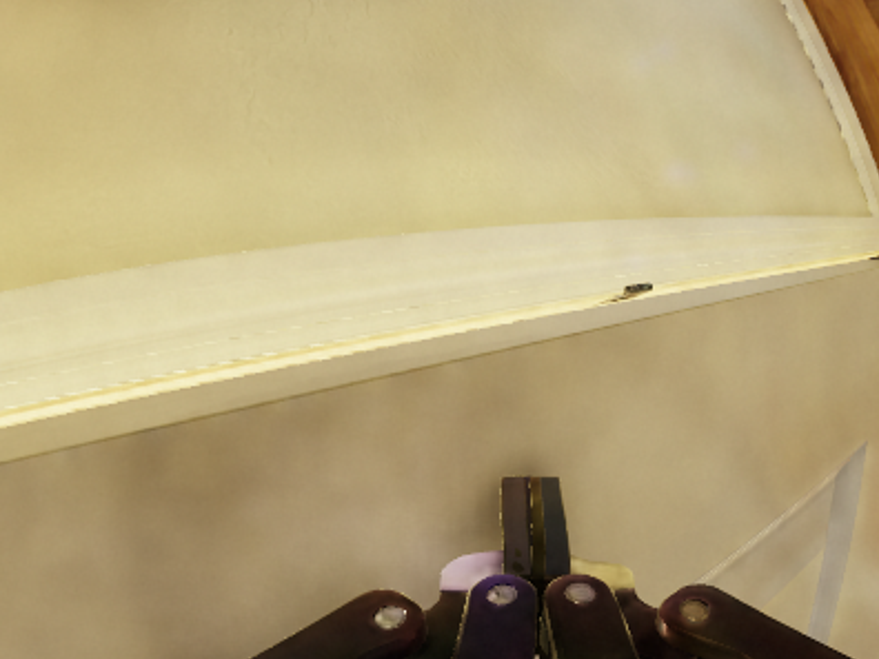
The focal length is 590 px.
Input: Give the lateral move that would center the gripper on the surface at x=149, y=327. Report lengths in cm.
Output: 21.6 cm left
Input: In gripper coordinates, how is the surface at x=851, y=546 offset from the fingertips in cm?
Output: 21.6 cm right / 13.8 cm down / 14.6 cm forward
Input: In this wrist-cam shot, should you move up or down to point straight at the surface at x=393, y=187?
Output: up
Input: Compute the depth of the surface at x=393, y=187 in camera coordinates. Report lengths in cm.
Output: 43.1 cm
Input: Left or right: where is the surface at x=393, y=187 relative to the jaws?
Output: left
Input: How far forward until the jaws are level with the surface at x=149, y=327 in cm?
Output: 18.0 cm
